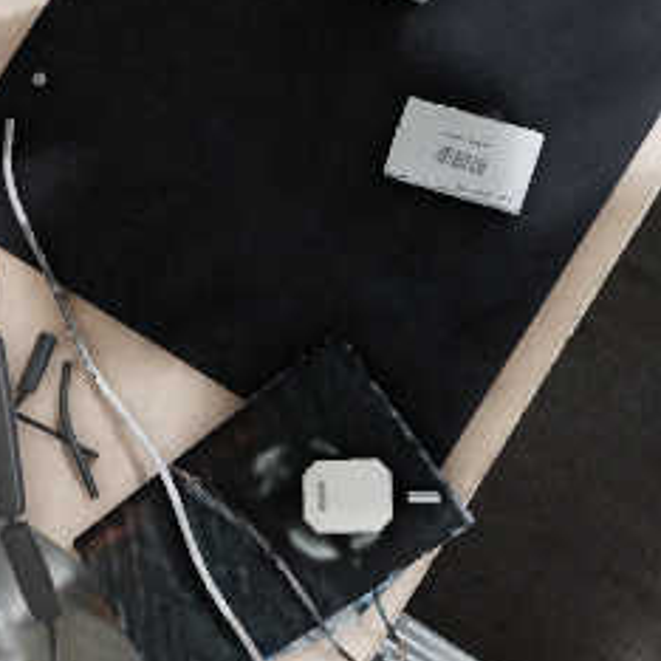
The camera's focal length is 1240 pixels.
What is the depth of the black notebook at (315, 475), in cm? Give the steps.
Physical size: about 14.1 cm
Opposite edges: (254, 396), (394, 576)
Size in pixels = sqrt((394 - 254)^2 + (576 - 396)^2) = 228 px
Distance from the camera = focal length * physical size / size in pixels = 1240 * 14.1 / 228 = 76.7 cm
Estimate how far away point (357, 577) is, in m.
0.756
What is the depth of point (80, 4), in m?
0.862
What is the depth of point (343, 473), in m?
0.746
